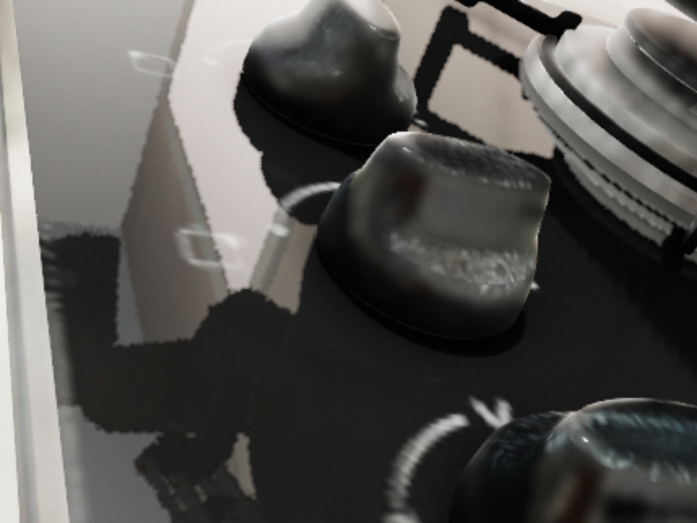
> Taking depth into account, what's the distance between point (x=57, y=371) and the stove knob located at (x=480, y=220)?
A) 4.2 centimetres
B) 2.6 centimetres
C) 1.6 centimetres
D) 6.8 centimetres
D
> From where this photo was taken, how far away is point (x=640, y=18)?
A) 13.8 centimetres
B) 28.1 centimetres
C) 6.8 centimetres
B
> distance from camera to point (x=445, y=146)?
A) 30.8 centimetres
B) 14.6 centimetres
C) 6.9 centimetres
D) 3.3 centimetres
B
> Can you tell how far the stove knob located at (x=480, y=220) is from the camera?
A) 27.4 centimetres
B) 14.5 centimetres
B
